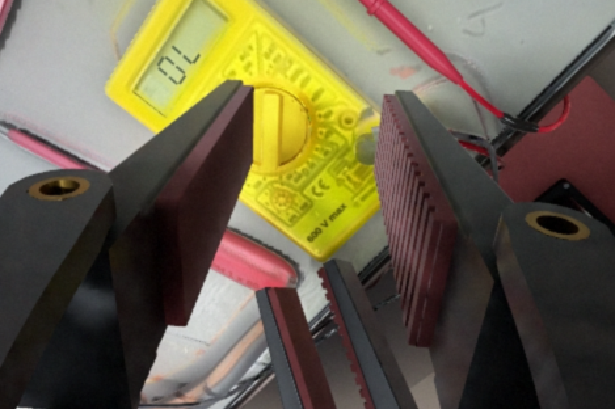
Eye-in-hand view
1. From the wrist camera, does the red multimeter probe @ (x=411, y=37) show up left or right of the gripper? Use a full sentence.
The side of the gripper that the red multimeter probe @ (x=411, y=37) is on is the right.
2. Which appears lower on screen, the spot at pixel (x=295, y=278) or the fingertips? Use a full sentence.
In the image, the spot at pixel (x=295, y=278) appears lower than the fingertips.
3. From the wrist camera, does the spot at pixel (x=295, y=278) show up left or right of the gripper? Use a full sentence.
The side of the gripper that the spot at pixel (x=295, y=278) is on is the left.
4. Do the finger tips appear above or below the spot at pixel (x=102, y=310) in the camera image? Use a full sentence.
The finger tips appear above the spot at pixel (x=102, y=310) in the camera image.
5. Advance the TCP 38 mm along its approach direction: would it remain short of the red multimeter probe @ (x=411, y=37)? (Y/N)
Y
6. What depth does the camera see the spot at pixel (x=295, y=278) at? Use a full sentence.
The z-distance from the camera to the spot at pixel (x=295, y=278) is 245 mm.
